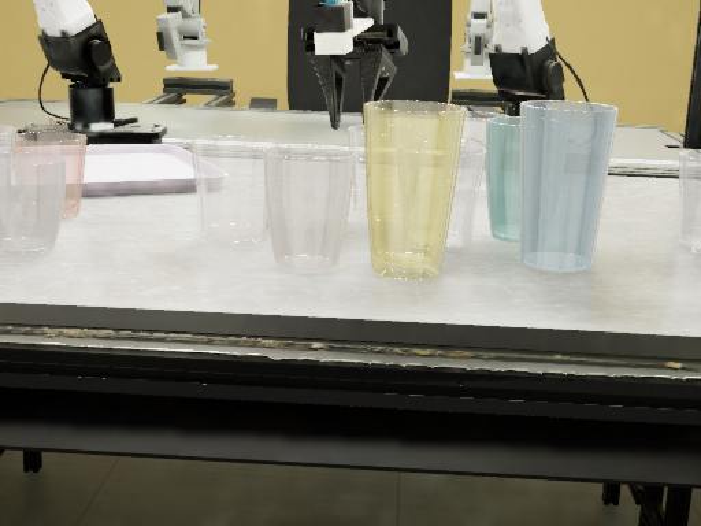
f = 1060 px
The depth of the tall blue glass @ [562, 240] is 35.9 inches.
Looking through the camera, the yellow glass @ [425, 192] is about 33.6 inches away.
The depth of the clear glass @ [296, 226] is 34.3 inches.
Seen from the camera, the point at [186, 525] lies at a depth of 78.9 inches.
